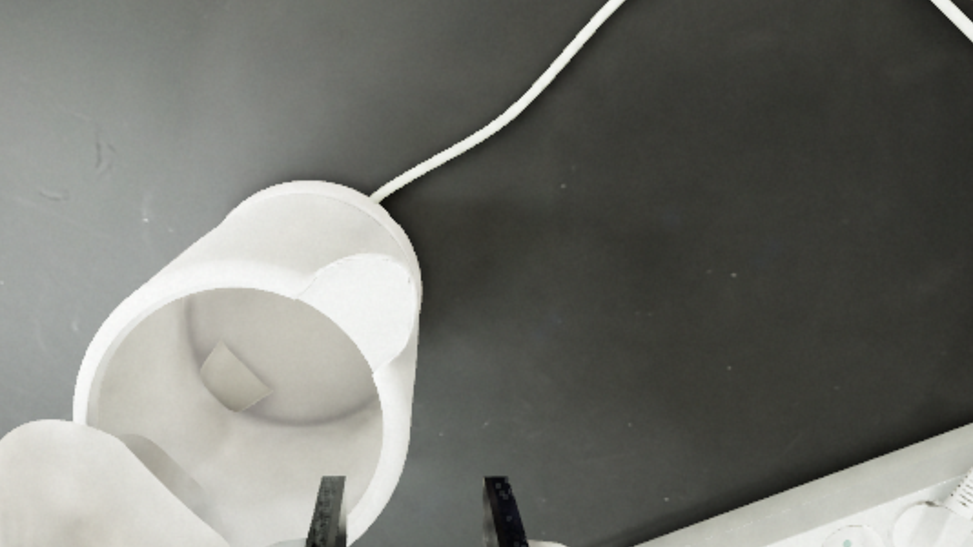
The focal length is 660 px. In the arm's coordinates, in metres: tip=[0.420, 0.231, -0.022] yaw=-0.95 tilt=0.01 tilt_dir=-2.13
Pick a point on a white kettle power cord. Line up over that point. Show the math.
White kettle power cord: at (465, 144)
Going straight down, the gripper lands at: (410, 412)
Offset right in the image ≈ 0.036 m
Offset up in the image ≈ 0.096 m
Image right, in the arm's axes = (cos(yaw), sin(yaw)) = (cos(-0.95), sin(-0.95)) = (0.582, -0.813)
Image up, in the arm's axes = (-sin(yaw), cos(yaw)) = (0.813, 0.582)
Move = offset right · image right + offset up · image up = 0.036 · (0.582, -0.813) + 0.096 · (0.813, 0.582) = (0.099, 0.027) m
Goal = tip + move = (0.420, 0.231) + (0.099, 0.027) = (0.519, 0.258) m
Distance to move = √(0.099² + 0.027²) = 0.103 m
Lined up before the move (within 0.02 m)? 0.103 ≥ 0.02, so no
